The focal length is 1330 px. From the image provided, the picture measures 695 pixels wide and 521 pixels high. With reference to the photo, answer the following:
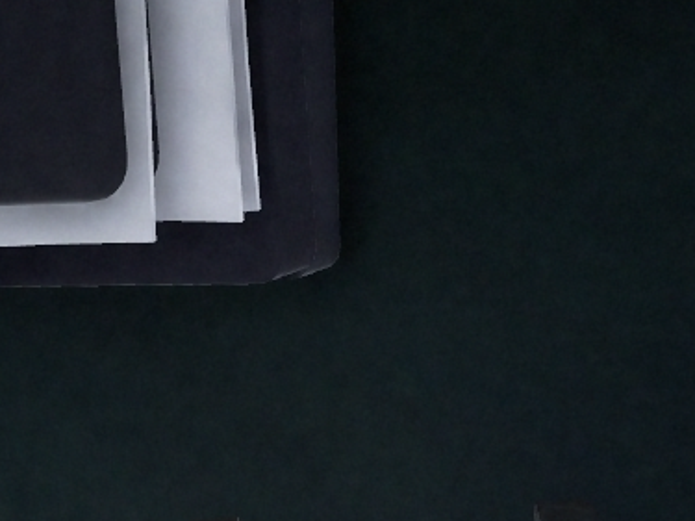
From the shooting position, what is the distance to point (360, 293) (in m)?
0.320

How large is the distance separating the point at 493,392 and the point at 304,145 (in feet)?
0.241

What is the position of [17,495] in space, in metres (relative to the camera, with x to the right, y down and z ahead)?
(-0.092, 0.066, 0.366)

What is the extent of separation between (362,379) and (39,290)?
0.094 m

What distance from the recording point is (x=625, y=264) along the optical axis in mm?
297

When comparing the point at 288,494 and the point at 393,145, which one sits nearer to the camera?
the point at 393,145

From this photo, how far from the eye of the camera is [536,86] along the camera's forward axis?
298 mm

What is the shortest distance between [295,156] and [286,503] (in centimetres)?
9.7

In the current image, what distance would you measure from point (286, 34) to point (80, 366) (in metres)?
0.118

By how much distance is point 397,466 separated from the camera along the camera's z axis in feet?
1.059

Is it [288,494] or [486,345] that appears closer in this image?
[486,345]

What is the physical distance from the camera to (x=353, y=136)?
31.5 cm

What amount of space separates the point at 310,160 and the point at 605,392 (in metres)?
0.084

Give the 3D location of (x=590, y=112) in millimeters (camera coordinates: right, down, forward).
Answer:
(53, -32, 295)

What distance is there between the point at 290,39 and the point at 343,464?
107 millimetres

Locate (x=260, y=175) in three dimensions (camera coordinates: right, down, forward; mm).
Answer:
(-18, -18, 276)

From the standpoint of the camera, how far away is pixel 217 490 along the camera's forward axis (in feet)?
1.122

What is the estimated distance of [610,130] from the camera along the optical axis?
294mm

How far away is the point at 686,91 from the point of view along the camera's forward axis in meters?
0.287

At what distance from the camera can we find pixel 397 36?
0.308m
